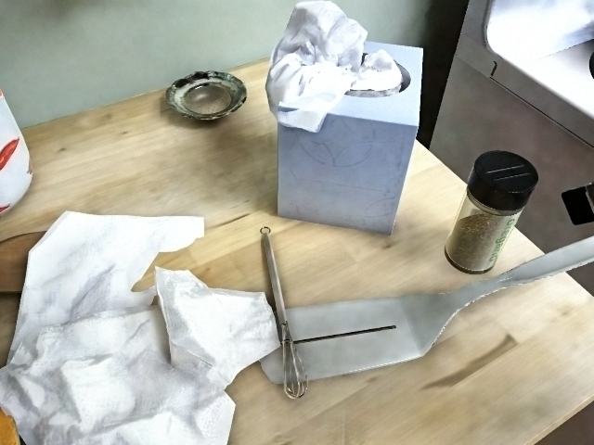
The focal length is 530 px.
| which farther the light blue tissue box seen at [311, 188] or the gray slotted spatula seen at [322, 360] | the light blue tissue box |
| more distant: the spice jar seen at [482, 224] or the crumpled white paper towels seen at [56, 387] | the spice jar |
| depth at the small whisk seen at [280, 303] | 440 millimetres |
